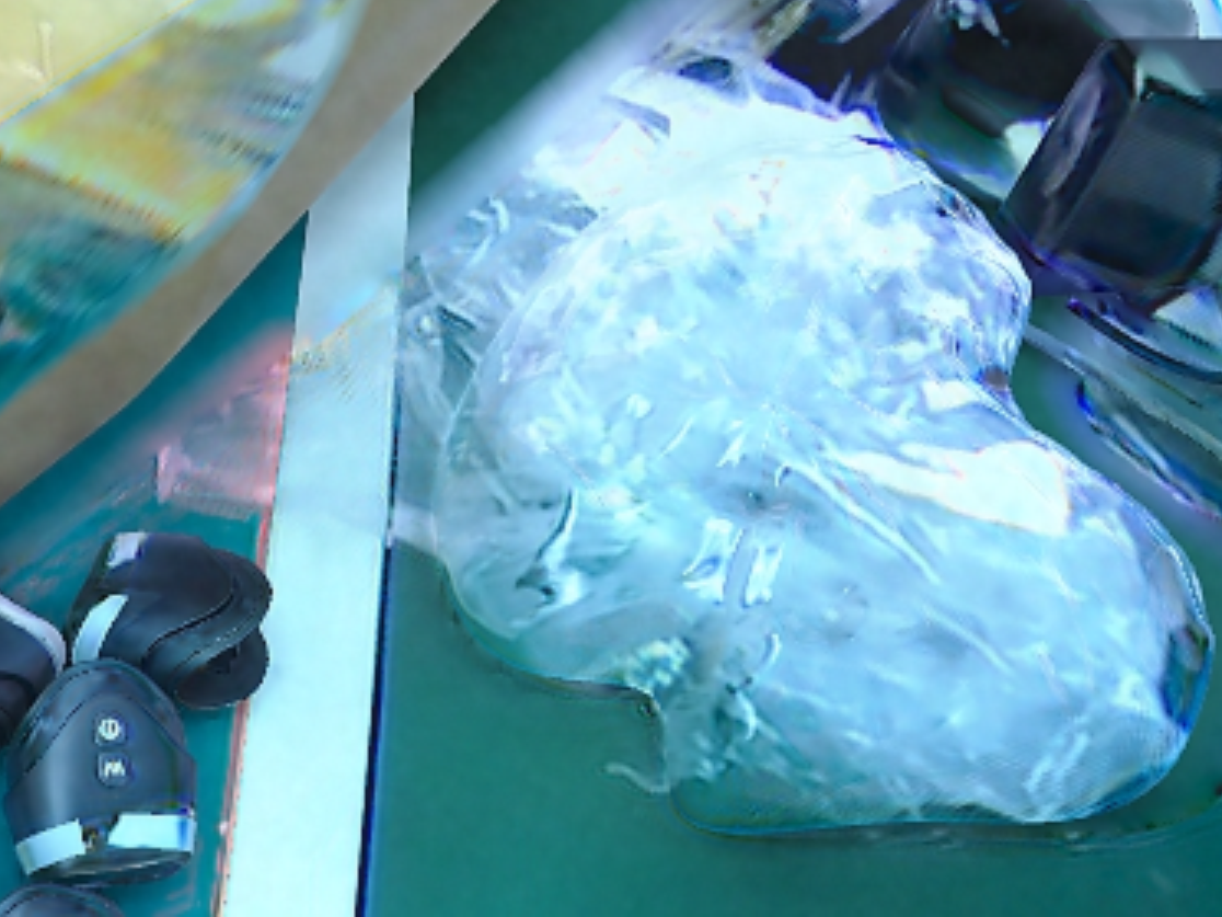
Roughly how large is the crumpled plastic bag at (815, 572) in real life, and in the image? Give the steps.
Physical span ≈ 25.9 cm
Opposite edges: (611, 208), (956, 821)
Span in pixels = √((956 - 611)² + (821 - 208)²) = 703 px
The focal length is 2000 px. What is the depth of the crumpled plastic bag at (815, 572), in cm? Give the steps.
Distance = focal length × physical span / span in pixels = 2000 × 25.9 / 703 = 73.7 cm
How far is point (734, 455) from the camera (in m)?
0.68
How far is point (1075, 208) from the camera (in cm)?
86.1
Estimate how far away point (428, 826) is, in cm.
62.3
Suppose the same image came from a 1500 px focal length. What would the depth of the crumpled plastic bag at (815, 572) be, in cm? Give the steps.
Distance = focal length × physical span / span in pixels = 1500 × 25.9 / 703 = 55.3 cm
